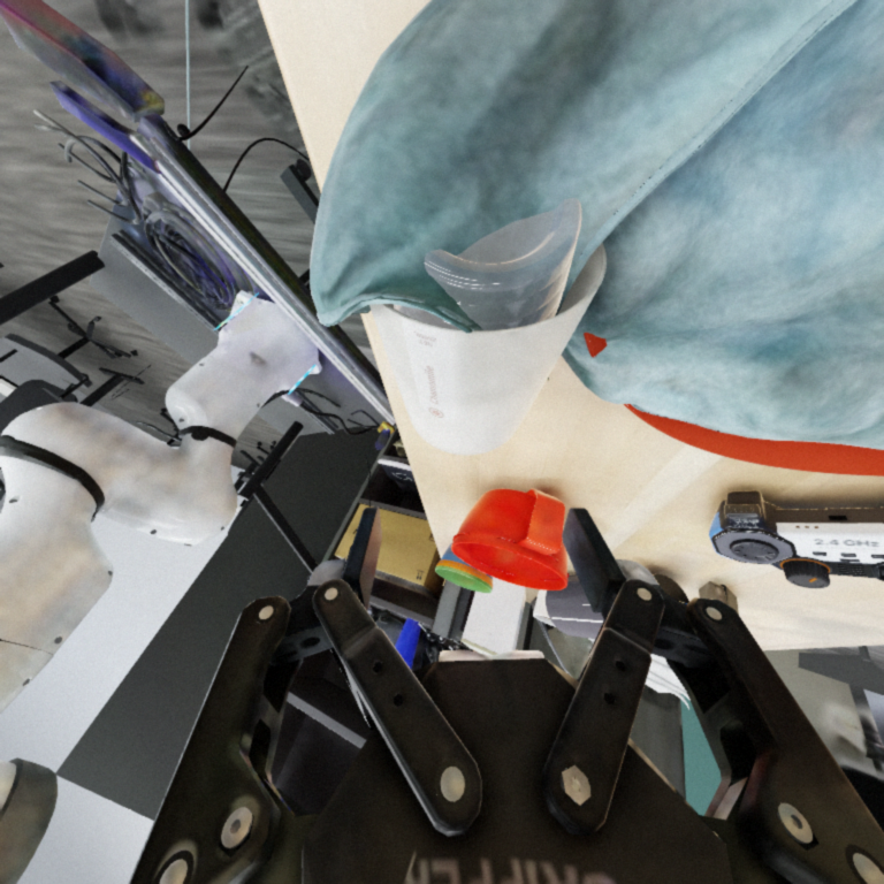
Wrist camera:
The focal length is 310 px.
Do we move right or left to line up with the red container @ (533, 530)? Right.
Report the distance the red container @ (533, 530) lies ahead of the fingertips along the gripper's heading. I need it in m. ~0.097 meters.
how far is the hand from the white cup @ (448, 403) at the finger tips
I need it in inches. ~2.0 inches.
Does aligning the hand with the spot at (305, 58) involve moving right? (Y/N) N.
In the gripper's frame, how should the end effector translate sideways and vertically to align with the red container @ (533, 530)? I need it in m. 0.075 meters to the right and 0.126 meters down.
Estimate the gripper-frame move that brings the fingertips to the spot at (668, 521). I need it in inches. 8.6 inches to the right, 5.2 inches down and 4.4 inches forward.
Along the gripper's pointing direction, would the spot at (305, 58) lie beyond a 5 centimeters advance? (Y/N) Y.
